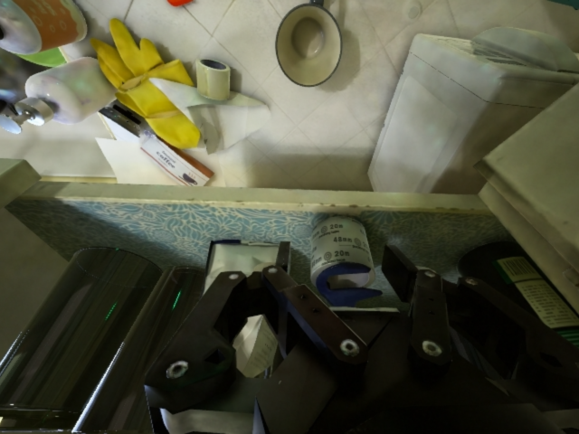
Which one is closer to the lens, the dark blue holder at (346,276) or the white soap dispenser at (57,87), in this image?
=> The dark blue holder
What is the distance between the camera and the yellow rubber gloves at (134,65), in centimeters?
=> Around 42.1 cm
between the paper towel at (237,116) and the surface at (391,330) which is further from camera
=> The paper towel at (237,116)
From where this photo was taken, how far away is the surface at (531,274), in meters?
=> Around 0.190 m
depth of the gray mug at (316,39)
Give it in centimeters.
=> Around 39.9 cm
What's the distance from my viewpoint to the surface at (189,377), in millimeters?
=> Around 65 mm
